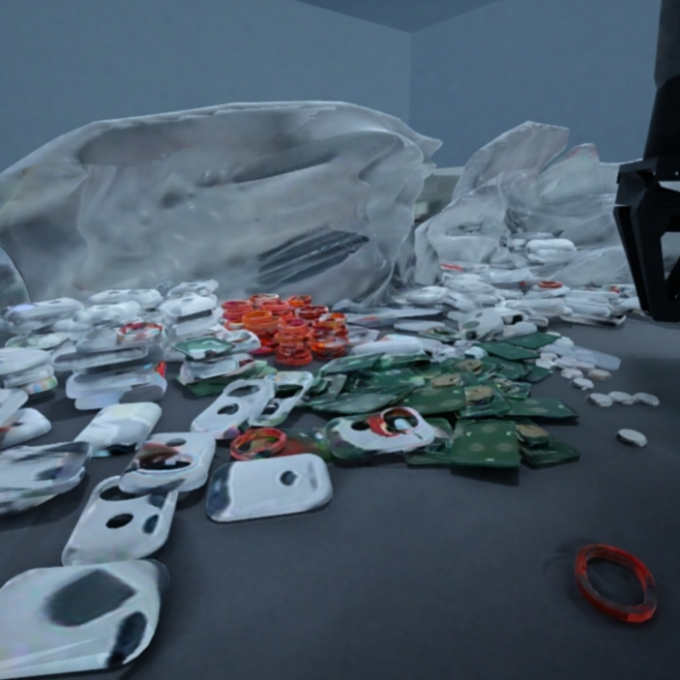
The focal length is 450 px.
**Question:** Tell me whether the surface at 404,211 is closer to the camera than the red ring at 238,453.
**Answer:** no

**Question:** Compare the depth of the surface at 536,373 and the surface at 143,180. Which is farther?
**Answer:** the surface at 143,180

**Question:** Need depth of the surface at 535,200 from the camera.
**Answer:** around 69 cm

**Question:** distance from camera to the surface at 500,280?
**Answer:** around 56 cm

